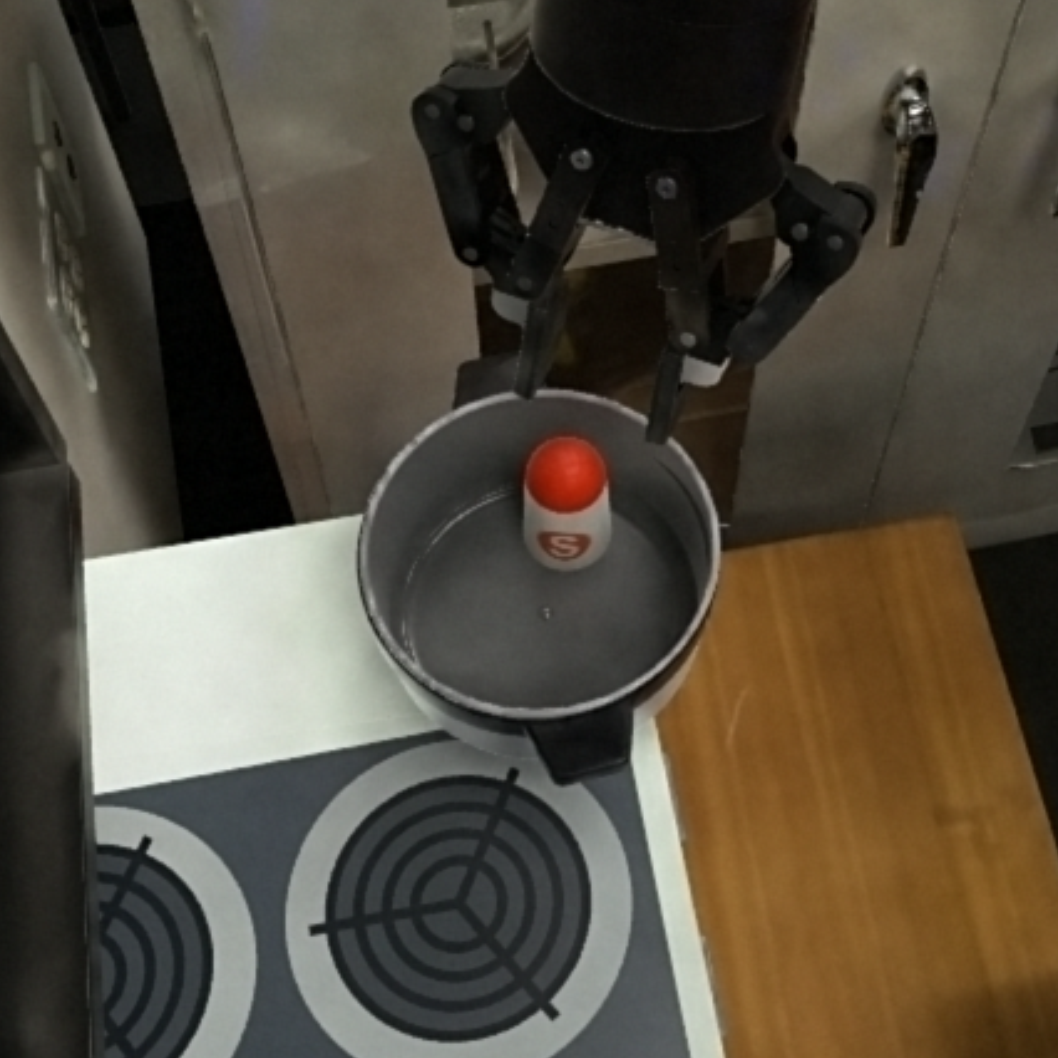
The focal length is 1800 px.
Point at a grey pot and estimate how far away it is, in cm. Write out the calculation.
Position in the image: (634, 622)
Edges: (450, 734), (622, 405)
Span in pixels = √((622 − 450)² + (734 − 405)²) = 371 px
True span ≈ 13.1 cm
Depth = focal length × true span ÷ span in pixels = 1800 × 13.1 ÷ 371 = 63.6 cm
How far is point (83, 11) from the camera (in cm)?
168.7
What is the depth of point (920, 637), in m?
1.243
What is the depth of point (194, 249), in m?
1.768
